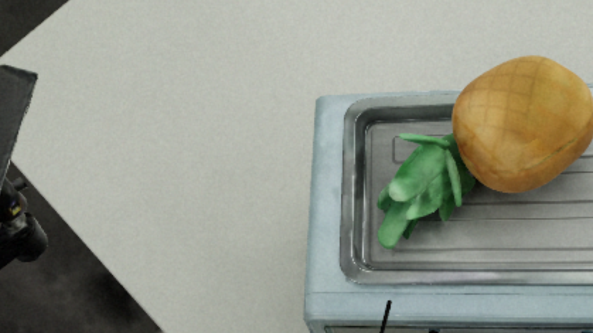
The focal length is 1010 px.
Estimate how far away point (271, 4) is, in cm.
111.3
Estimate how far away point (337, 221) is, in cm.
72.6
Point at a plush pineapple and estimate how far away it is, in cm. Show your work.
Pixel: (527, 119)
Edge pixels: (379, 195), (590, 90)
Apparent span = √((590 − 379)² + (195 − 90)²) = 236 px
Physical span ≈ 15.5 cm
Distance from the camera = focal length × physical span / apparent span = 1010 × 15.5 / 236 = 66.3 cm
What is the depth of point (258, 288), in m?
0.94
